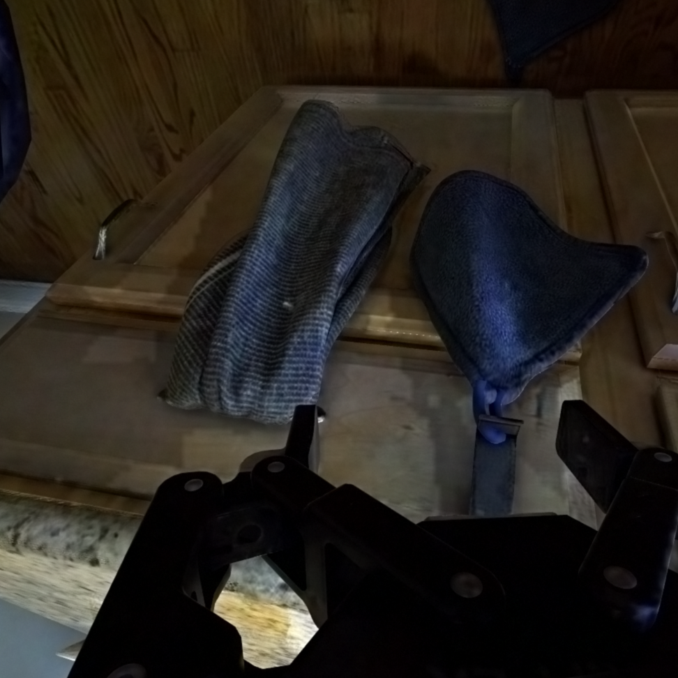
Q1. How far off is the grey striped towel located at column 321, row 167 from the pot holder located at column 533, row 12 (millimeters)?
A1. 591

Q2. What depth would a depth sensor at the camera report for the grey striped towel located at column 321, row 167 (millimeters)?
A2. 433

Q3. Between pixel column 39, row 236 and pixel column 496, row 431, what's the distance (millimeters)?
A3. 1595

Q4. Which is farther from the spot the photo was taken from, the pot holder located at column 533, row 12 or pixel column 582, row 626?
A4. pot holder located at column 533, row 12

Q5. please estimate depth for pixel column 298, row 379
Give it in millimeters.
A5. 296

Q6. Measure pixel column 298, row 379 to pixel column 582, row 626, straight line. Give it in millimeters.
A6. 240

